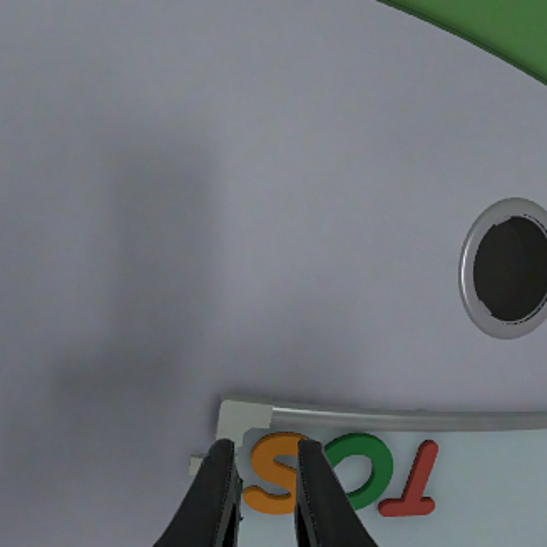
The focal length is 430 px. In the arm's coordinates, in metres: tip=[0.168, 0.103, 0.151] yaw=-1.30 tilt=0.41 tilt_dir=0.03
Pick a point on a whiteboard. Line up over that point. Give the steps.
Whiteboard: pixel (524, 541)
Spot straight below the gripper: (247, 353)
Error right in the picture ~ 0.172 m
Error up in the picture ~ -0.142 m
Picture right, in the arm's axes = (cos(yaw), sin(yaw)) = (cos(-1.30), sin(-1.30)) = (0.267, -0.964)
Picture up, in the arm's axes = (-sin(yaw), cos(yaw)) = (0.964, 0.267)
Move = error right * picture right + error up * picture up = 0.172 * (0.267, -0.964) + (-0.142) * (0.964, 0.267) = (-0.091, -0.204) m
Goal = tip + move = (0.168, 0.103) + (-0.091, -0.204) = (0.077, -0.101) m
Distance to move = sqrt((-0.091)**2 + (-0.204)**2) = 0.223 m
Lined up before the move (within 0.02 m)? 0.223 >= 0.02, so no
